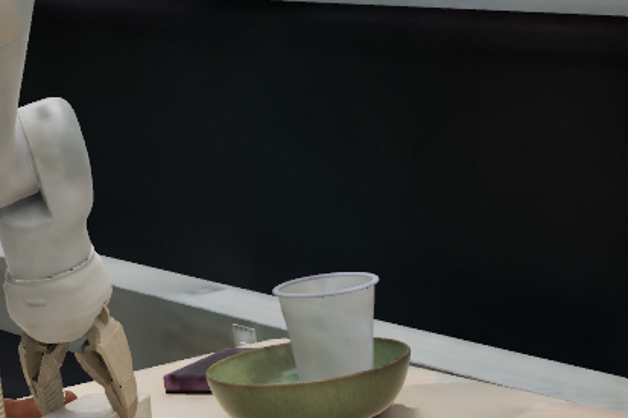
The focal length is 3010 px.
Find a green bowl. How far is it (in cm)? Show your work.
Pixel: (327, 405)
Endpoints: (213, 393), (404, 383)
Apparent size = √((404 − 213)² + (393 − 383)²) = 191 px
Physical size ≈ 18.4 cm
Depth = focal length × physical size ÷ apparent size = 3010 × 18.4 ÷ 191 = 290.0 cm
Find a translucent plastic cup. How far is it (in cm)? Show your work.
Pixel: (314, 304)
Endpoints: (287, 333), (373, 316)
Apparent size = √((373 − 287)² + (333 − 316)²) = 88 px
Physical size ≈ 8.4 cm
Depth = focal length × physical size ÷ apparent size = 3010 × 8.4 ÷ 88 = 287.3 cm
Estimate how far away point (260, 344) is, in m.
3.375
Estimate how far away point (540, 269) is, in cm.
331.2
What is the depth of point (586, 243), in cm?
321.5
